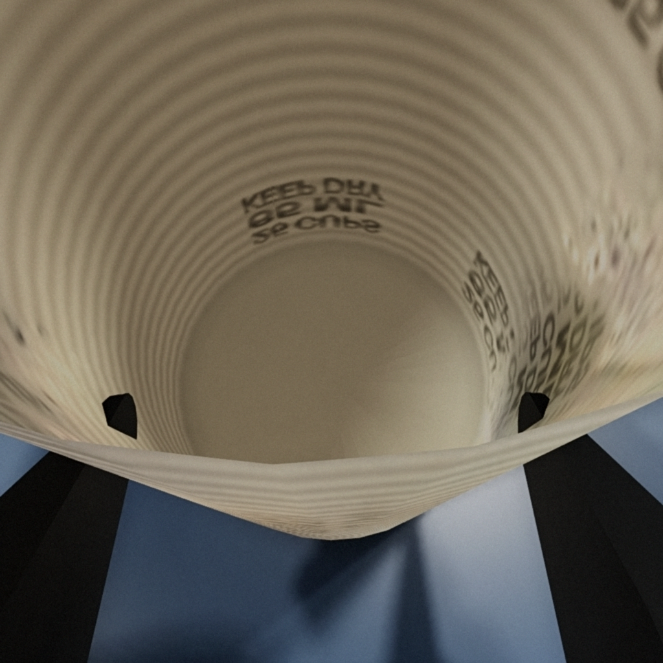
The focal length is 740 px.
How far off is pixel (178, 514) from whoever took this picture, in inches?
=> 5.0
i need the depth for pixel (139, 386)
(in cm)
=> 10.3
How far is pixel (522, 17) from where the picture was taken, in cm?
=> 7.1
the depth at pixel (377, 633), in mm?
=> 121
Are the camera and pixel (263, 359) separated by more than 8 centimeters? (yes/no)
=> Yes.
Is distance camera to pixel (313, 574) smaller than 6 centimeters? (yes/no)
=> No.
